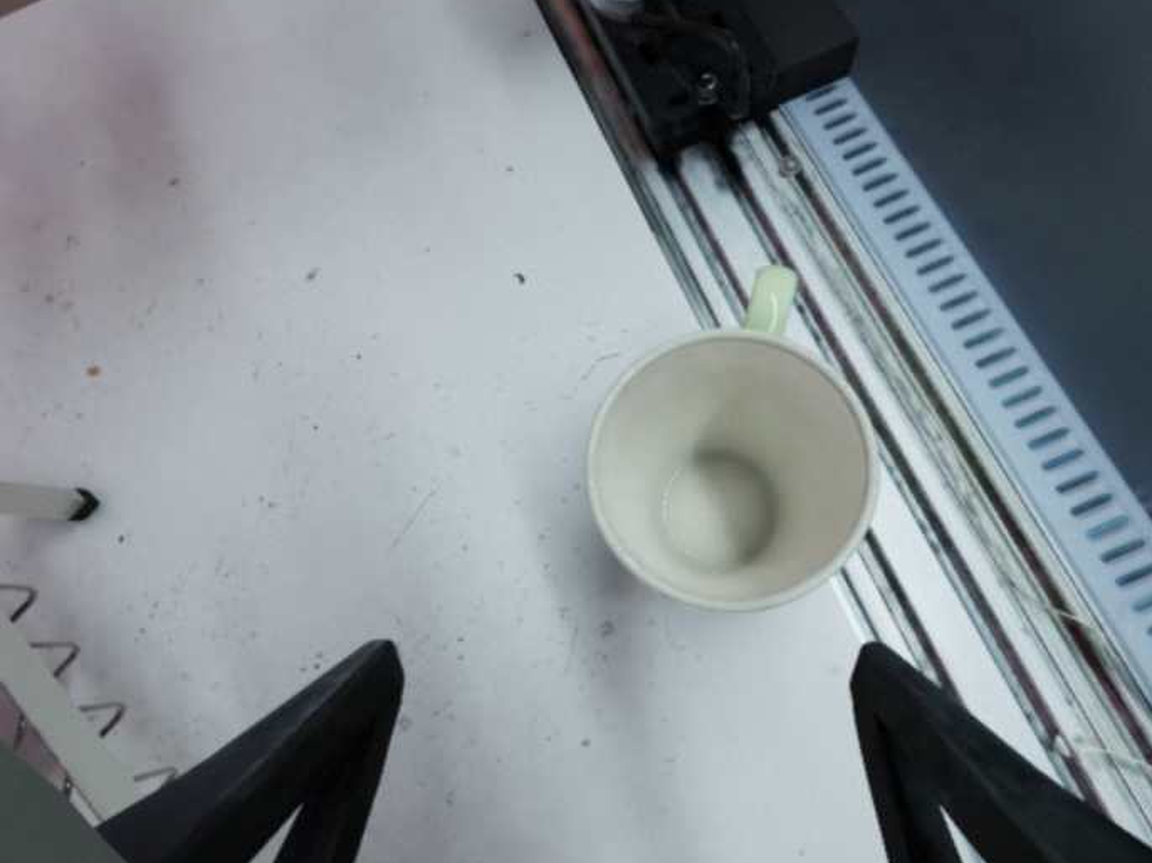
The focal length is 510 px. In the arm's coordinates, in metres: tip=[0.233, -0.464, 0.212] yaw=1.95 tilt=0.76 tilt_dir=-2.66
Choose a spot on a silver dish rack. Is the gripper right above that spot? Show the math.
Silver dish rack: pixel (22, 662)
Going straight down, the gripper lands at: (665, 618)
Error right in the image ≈ -0.208 m
Error up in the image ≈ -0.011 m
Image right, in the arm's axes = (cos(yaw), sin(yaw)) = (cos(1.95), sin(1.95)) = (-0.370, 0.929)
Image up, in the arm's axes = (-sin(yaw), cos(yaw)) = (-0.929, -0.370)
Move = error right × image right + error up × image up = -0.208 × (-0.370, 0.929) + (-0.011) × (-0.929, -0.370) = (0.087, -0.189) m
Target = tip + move = (0.233, -0.464) + (0.087, -0.189) = (0.320, -0.653) m
Distance to move = √(0.087² + (-0.189)²) = 0.208 m
Lined up (within 0.02 m)? 0.208 ≥ 0.02, so no
